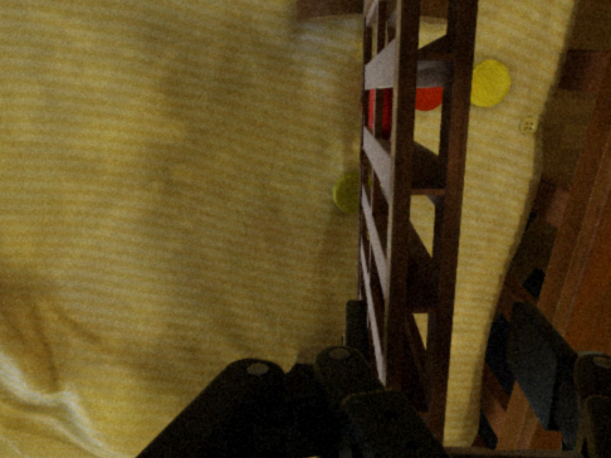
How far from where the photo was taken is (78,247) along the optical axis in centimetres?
42.4

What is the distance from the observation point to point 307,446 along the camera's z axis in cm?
11.8

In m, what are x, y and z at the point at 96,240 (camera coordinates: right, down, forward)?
(-0.163, 0.010, 0.423)

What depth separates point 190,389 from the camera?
1.334 ft

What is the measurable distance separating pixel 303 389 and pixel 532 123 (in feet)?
1.12

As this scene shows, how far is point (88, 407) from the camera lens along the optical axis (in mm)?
404

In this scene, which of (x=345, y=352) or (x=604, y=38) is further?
(x=604, y=38)

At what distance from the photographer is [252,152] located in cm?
40.0

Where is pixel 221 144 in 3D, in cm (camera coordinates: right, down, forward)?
(-6.2, -6.3, 40.3)

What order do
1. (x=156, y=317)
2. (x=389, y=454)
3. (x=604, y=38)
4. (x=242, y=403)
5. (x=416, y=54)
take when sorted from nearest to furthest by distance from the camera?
(x=389, y=454)
(x=242, y=403)
(x=416, y=54)
(x=156, y=317)
(x=604, y=38)

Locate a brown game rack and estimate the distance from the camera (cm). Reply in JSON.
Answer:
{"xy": [396, 254], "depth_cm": 14.6}

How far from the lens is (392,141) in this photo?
0.476 ft

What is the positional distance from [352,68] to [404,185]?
0.25 meters

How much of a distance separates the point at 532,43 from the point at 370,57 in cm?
13.7

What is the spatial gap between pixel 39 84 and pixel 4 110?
0.106ft

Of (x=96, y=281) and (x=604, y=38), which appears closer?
(x=96, y=281)

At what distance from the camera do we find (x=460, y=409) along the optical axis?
477mm

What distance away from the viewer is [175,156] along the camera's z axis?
40.7 cm
